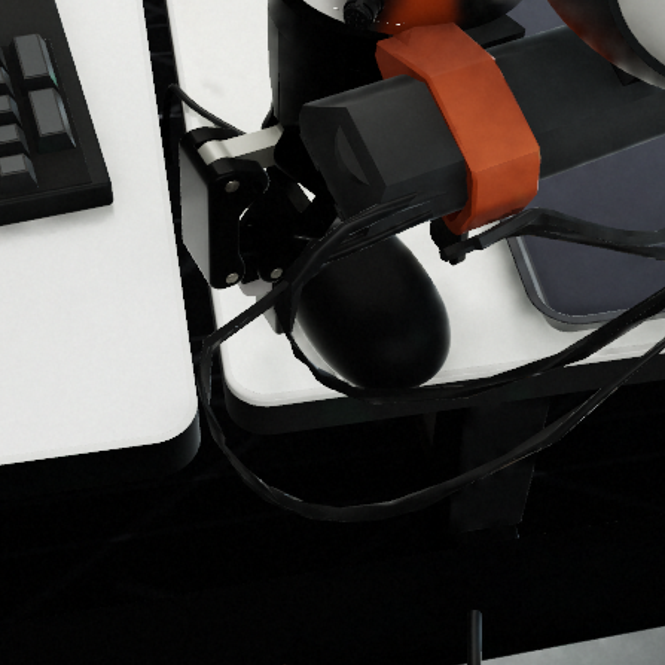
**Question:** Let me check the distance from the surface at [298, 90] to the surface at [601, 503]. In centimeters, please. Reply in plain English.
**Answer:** It's about 103.6 cm.

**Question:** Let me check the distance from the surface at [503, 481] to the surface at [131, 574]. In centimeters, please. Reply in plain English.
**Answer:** It's about 37.4 cm.

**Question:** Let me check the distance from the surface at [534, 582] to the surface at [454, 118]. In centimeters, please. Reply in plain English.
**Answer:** It's about 40.6 cm.

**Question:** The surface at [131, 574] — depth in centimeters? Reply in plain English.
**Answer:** 136.5 cm, roughly.

